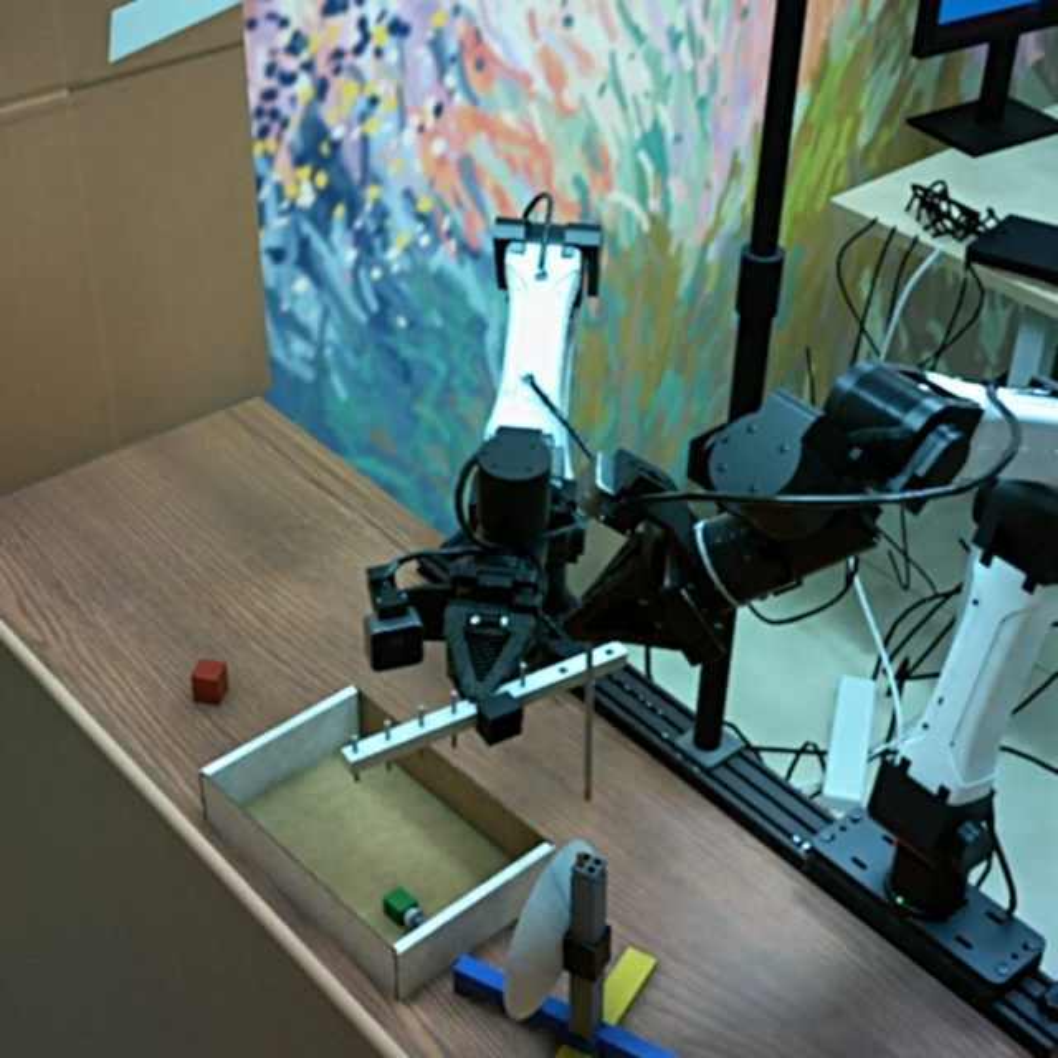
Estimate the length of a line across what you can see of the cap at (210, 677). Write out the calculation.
Physical size ≈ 4.2 cm
Endpoints: (206, 704), (213, 661)
Size in pixels = √((213 - 206)² + (704 - 661)²) = 44 px
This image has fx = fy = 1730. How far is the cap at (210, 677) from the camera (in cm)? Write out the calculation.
Distance from the camera = focal length · physical size / size in pixels = 1730 · 4.2 / 44 = 165.1 cm
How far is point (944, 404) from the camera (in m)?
1.026
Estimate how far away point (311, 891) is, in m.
1.426
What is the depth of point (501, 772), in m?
1.598
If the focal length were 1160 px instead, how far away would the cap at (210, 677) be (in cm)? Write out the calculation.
Distance from the camera = focal length · physical size / size in pixels = 1160 · 4.2 / 44 = 110.7 cm
